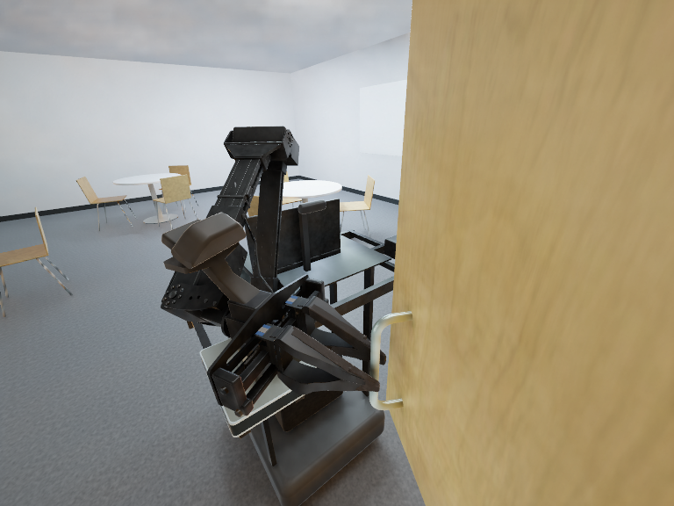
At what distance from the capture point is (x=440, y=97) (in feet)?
0.48

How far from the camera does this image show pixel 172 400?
166.3cm

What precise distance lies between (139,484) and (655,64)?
191.2 centimetres

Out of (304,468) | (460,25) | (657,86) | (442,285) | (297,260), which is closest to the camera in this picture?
(657,86)

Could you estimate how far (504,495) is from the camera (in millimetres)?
130

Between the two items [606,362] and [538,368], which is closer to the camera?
[606,362]

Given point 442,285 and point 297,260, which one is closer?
point 442,285

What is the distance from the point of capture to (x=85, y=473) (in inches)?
51.98

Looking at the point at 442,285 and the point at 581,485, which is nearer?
the point at 581,485

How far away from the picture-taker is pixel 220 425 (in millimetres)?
1511

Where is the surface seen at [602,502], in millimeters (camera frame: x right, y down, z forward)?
(82, 77, 85)

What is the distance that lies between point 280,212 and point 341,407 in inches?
46.71

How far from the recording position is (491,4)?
0.352 ft

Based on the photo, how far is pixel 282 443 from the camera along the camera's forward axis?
1210 millimetres

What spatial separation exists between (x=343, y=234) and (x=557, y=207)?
48.60 inches

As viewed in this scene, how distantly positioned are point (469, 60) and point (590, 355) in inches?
4.90

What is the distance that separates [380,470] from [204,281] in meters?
1.44

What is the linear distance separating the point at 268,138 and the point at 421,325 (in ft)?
1.29

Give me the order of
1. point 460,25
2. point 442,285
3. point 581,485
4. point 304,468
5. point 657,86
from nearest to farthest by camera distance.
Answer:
point 657,86 < point 581,485 < point 460,25 < point 442,285 < point 304,468

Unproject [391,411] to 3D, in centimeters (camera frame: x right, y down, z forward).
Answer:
(5.9, 16.9, 29.4)

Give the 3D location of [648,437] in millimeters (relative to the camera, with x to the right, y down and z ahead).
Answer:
(81, 48, 72)

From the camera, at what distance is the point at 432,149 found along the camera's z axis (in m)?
0.16

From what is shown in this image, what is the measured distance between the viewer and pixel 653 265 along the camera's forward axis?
0.07 meters
